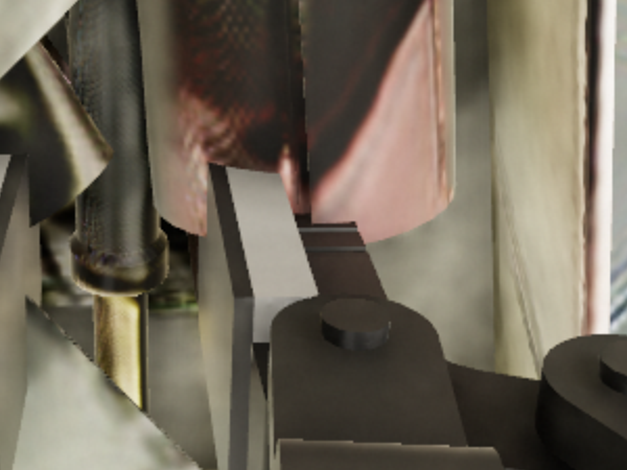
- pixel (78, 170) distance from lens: 127mm
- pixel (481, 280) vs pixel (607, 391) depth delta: 68mm
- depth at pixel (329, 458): 72mm
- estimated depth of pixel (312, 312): 97mm
